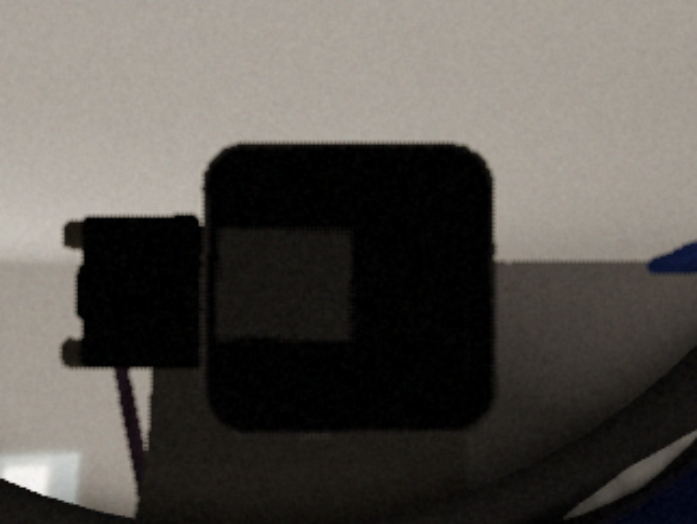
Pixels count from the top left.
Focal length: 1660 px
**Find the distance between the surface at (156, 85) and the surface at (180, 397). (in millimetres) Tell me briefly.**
Somewhere around 17 mm.

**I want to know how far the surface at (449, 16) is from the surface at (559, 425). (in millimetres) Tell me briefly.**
Around 24 mm.

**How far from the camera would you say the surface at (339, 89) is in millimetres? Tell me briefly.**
Close to 92 mm.

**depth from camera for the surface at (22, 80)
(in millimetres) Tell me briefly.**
It's 92 mm away.

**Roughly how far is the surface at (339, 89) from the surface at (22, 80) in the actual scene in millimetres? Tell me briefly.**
My estimate is 18 mm.

